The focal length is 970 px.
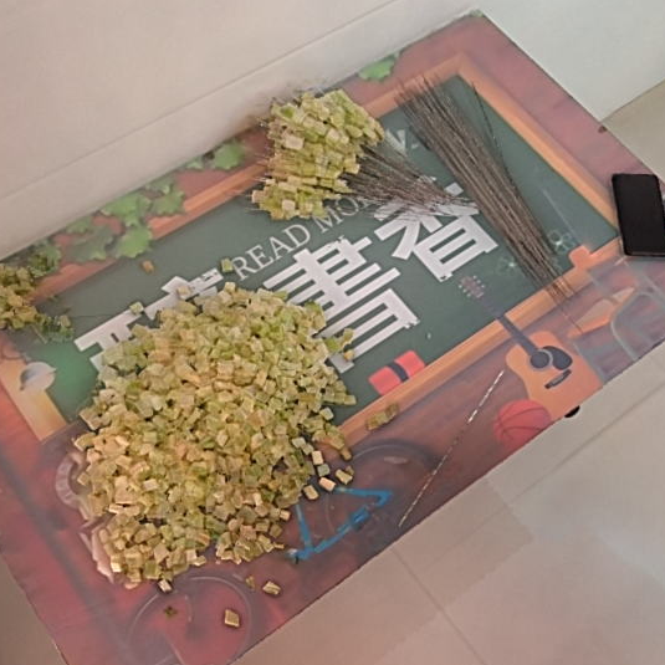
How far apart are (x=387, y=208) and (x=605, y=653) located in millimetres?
1071

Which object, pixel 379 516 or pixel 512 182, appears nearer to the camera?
pixel 379 516

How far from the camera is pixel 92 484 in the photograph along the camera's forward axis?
131.6cm

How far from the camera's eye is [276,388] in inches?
54.88

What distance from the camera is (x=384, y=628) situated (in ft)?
6.546

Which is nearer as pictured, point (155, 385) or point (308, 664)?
point (155, 385)

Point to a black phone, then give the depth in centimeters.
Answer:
(638, 192), 162.8 centimeters

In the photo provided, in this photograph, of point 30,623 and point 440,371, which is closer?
point 440,371

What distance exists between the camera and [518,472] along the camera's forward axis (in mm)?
2179

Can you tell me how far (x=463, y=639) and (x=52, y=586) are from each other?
1.012 metres

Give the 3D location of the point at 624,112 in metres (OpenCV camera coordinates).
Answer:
(0.817, -0.615, 2.719)

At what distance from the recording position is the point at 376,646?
6.484 ft

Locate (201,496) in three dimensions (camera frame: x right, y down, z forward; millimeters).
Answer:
(-177, 223, 1322)

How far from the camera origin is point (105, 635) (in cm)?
123.9

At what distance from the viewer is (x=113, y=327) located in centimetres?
145.3

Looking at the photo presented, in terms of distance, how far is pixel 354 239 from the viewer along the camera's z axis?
1557 mm

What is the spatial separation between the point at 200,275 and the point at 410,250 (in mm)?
335

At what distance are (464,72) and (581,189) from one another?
30.9cm
